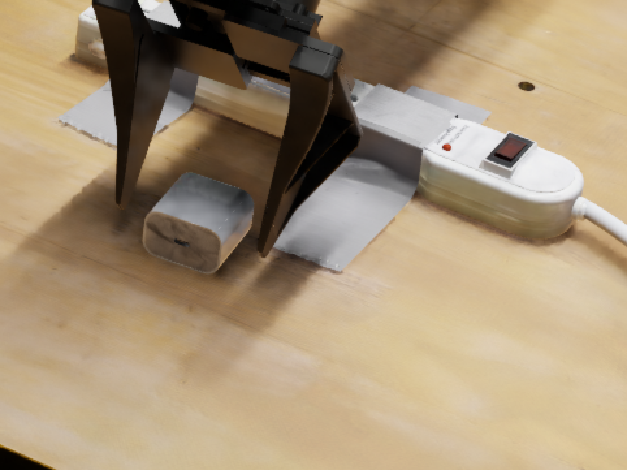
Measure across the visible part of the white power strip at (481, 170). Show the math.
Physical span ≈ 9.0 cm
Opposite edges: (422, 148), (585, 211)
Span in the image = sqrt((585 - 422)^2 + (211 - 148)^2) = 175 px
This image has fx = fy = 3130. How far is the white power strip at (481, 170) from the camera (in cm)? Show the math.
Distance = focal length * physical span / span in the image = 3130 * 9.0 / 175 = 161.0 cm
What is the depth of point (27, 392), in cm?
145.3
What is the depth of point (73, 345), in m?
1.49
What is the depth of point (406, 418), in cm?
148.1
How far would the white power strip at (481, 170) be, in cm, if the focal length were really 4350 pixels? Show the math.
Distance = focal length * physical span / span in the image = 4350 * 9.0 / 175 = 223.7 cm
